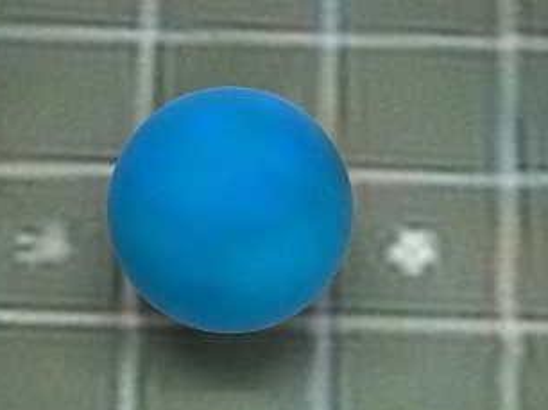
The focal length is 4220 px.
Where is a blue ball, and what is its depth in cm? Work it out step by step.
Position in the image: (219, 185)
Edge pixels: (230, 85), (230, 332)
Span in pixels = 332 - 85 = 247 px
Physical span ≈ 6.3 cm
Depth = focal length * physical span / span in pixels = 4220 * 6.3 / 247 = 107.6 cm
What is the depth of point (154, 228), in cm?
106.3
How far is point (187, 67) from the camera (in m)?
1.157
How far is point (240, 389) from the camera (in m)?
1.093
